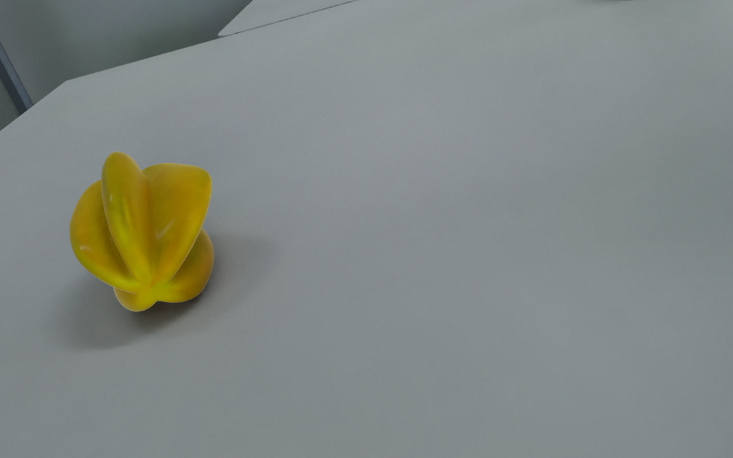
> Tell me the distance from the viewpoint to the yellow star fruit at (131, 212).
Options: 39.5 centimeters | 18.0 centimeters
39.5 centimeters
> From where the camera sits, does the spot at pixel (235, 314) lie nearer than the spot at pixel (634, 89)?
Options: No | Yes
Yes
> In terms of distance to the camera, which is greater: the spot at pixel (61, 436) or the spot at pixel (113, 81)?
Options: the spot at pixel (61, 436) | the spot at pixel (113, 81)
the spot at pixel (113, 81)
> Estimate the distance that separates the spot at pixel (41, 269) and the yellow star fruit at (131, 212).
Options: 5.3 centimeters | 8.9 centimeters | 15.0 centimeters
15.0 centimeters
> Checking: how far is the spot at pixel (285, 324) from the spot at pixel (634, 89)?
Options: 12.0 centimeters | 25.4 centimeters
25.4 centimeters
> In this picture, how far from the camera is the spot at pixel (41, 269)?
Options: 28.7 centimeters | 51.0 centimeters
51.0 centimeters
